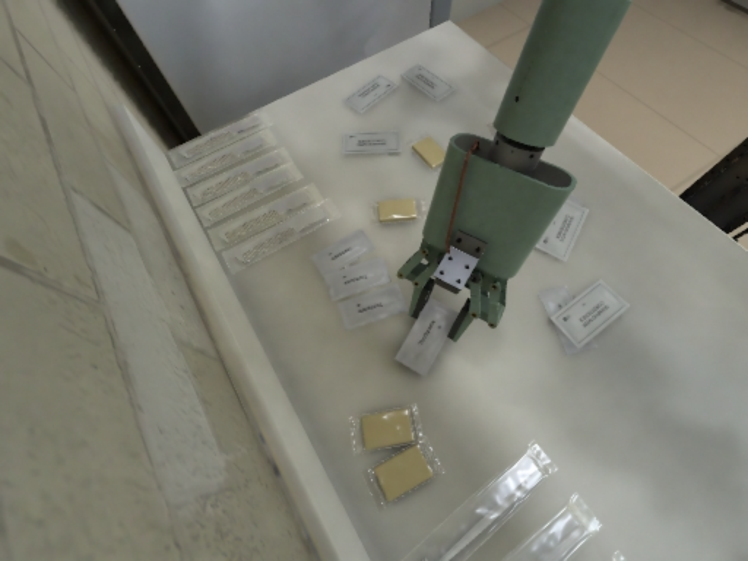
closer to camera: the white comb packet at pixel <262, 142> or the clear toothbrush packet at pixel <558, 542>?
clear toothbrush packet
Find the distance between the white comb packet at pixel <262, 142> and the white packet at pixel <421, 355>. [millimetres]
425
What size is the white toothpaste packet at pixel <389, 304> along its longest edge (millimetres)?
82
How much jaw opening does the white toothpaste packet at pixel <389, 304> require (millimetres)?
38
